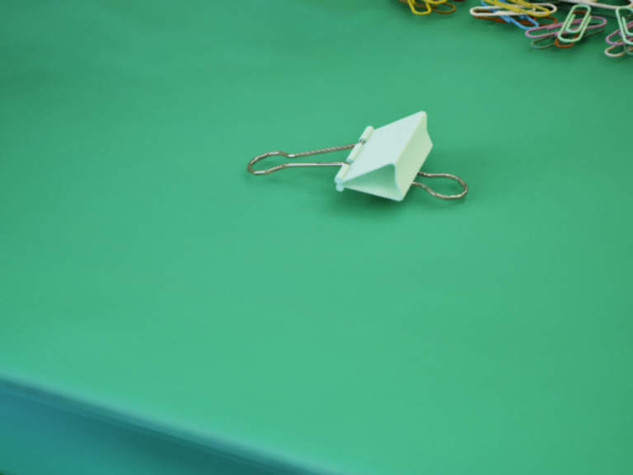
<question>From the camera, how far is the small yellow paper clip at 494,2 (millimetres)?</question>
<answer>779</answer>
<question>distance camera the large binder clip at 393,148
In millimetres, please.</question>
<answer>673</answer>
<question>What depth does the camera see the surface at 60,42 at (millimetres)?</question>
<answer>775</answer>
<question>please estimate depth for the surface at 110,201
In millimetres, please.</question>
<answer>683</answer>
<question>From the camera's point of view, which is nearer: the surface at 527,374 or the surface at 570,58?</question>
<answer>surface at 527,374</answer>
